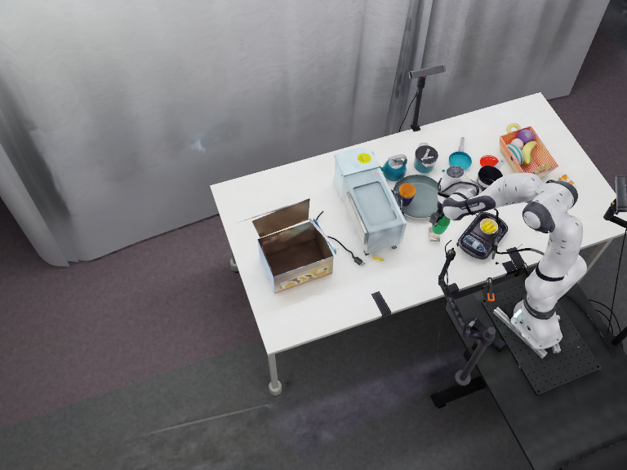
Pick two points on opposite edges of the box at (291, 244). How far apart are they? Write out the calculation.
Real span ≈ 31.2 cm
Edges: (260, 259), (322, 230)
Apparent span = √((322 − 260)² + (259 − 230)²) = 68 px
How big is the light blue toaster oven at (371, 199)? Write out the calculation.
Real span ≈ 49.8 cm
Edges: (350, 150), (393, 249)
Apparent span = √((393 − 350)² + (249 − 150)²) = 108 px
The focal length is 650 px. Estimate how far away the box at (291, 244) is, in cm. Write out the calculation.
Depth = focal length × real span / apparent span = 650 × 31.2 / 68 = 298.2 cm
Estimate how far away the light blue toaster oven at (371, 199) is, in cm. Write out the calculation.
Depth = focal length × real span / apparent span = 650 × 49.8 / 108 = 299.7 cm
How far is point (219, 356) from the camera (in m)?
3.529
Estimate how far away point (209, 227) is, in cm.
395.7
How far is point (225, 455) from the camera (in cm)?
326.0
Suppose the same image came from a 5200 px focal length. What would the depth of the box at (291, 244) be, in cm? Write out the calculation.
Depth = focal length × real span / apparent span = 5200 × 31.2 / 68 = 2385.9 cm
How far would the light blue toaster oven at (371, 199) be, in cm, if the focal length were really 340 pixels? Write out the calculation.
Depth = focal length × real span / apparent span = 340 × 49.8 / 108 = 156.8 cm
